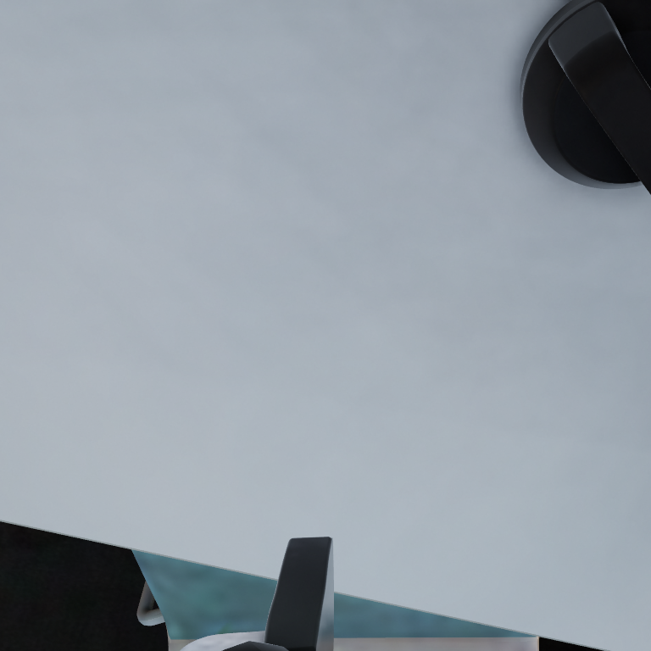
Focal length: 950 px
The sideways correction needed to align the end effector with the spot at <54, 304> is 7.2 in to the left.
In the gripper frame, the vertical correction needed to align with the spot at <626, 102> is 3.3 in up.
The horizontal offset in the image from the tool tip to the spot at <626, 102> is 1.7 in to the right.
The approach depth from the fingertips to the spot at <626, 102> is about 6.3 in.
